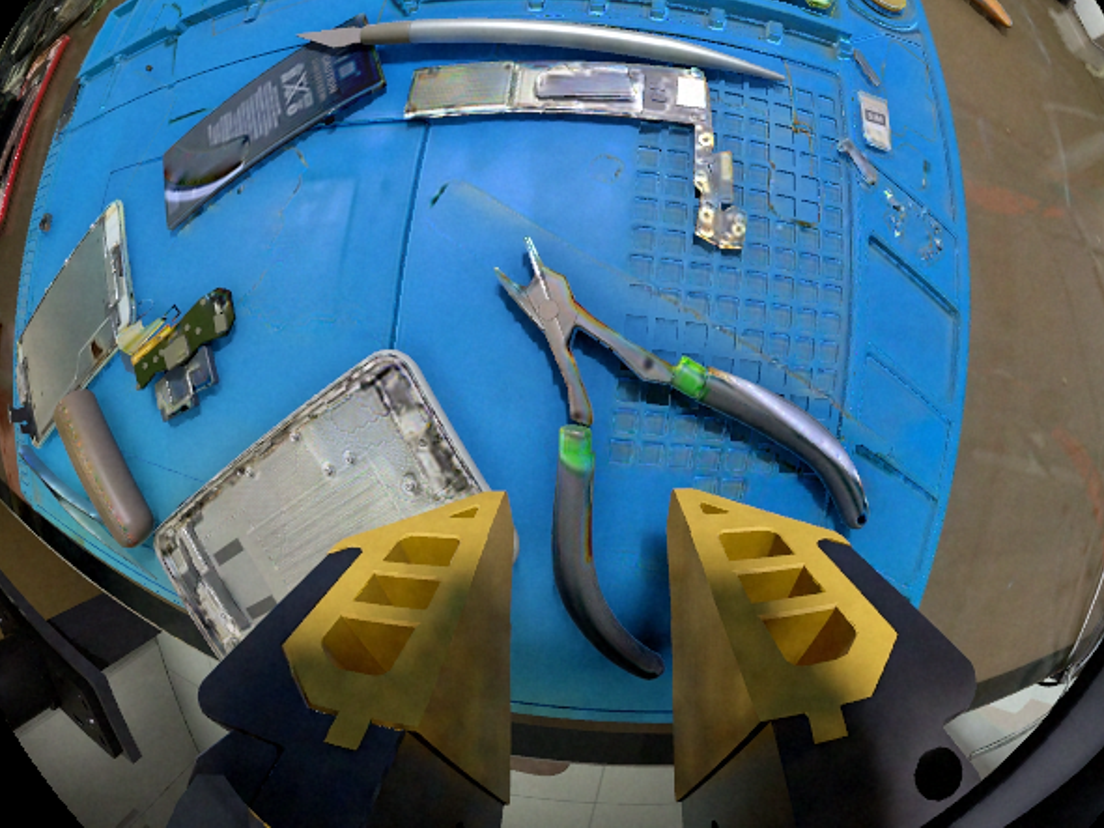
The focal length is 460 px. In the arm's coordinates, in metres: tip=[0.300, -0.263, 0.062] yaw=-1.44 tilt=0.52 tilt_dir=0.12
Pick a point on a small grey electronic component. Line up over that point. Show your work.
Small grey electronic component: at (185, 387)
Going straight down, the gripper lands at: (589, 488)
Error right in the image ≈ -0.132 m
Error up in the image ≈ 0.024 m
Image right, in the arm's axes = (cos(yaw), sin(yaw)) = (cos(-1.44), sin(-1.44)) = (0.130, -0.991)
Image up, in the arm's axes = (-sin(yaw), cos(yaw)) = (0.991, 0.130)
Move = error right × image right + error up × image up = -0.132 × (0.130, -0.991) + 0.024 × (0.991, 0.130) = (0.007, 0.134) m
Target = tip + move = (0.300, -0.263) + (0.007, 0.134) = (0.307, -0.129) m
Distance to move = √(0.007² + 0.134²) = 0.134 m
Lined up before moving (within 0.02 m)? 0.134 ≥ 0.02, so no
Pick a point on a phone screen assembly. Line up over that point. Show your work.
Phone screen assembly: at (101, 311)
Going straight down, the gripper lands at: (589, 488)
Error right in the image ≈ -0.195 m
Error up in the image ≈ 0.056 m
Image right, in the arm's axes = (cos(yaw), sin(yaw)) = (cos(-1.44), sin(-1.44)) = (0.130, -0.991)
Image up, in the arm's axes = (-sin(yaw), cos(yaw)) = (0.991, 0.130)
Move = error right × image right + error up × image up = -0.195 × (0.130, -0.991) + 0.056 × (0.991, 0.130) = (0.030, 0.201) m
Target = tip + move = (0.300, -0.263) + (0.030, 0.201) = (0.330, -0.062) m
Distance to move = √(0.030² + 0.201²) = 0.203 m
Lined up before moving (within 0.02 m)? 0.203 ≥ 0.02, so no
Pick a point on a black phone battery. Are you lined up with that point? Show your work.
Black phone battery: at (350, 71)
Going straight down, the gripper lands at: (589, 488)
Error right in the image ≈ -0.073 m
Error up in the image ≈ 0.123 m
Image right, in the arm's axes = (cos(yaw), sin(yaw)) = (cos(-1.44), sin(-1.44)) = (0.130, -0.991)
Image up, in the arm's axes = (-sin(yaw), cos(yaw)) = (0.991, 0.130)
Move = error right × image right + error up × image up = -0.073 × (0.130, -0.991) + 0.123 × (0.991, 0.130) = (0.112, 0.088) m
Target = tip + move = (0.300, -0.263) + (0.112, 0.088) = (0.412, -0.175) m
Distance to move = √(0.112² + 0.088²) = 0.142 m
Lined up (within 0.02 m)? 0.142 ≥ 0.02, so no
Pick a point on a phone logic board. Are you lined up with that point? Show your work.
Phone logic board: at (505, 79)
Going straight down, the gripper lands at: (589, 488)
Error right in the image ≈ -0.022 m
Error up in the image ≈ 0.110 m
Image right, in the arm's axes = (cos(yaw), sin(yaw)) = (cos(-1.44), sin(-1.44)) = (0.130, -0.991)
Image up, in the arm's axes = (-sin(yaw), cos(yaw)) = (0.991, 0.130)
Move = error right × image right + error up × image up = -0.022 × (0.130, -0.991) + 0.110 × (0.991, 0.130) = (0.106, 0.036) m
Target = tip + move = (0.300, -0.263) + (0.106, 0.036) = (0.406, -0.227) m
Distance to move = √(0.106² + 0.036²) = 0.112 m
Lined up (within 0.02 m)? 0.112 ≥ 0.02, so no
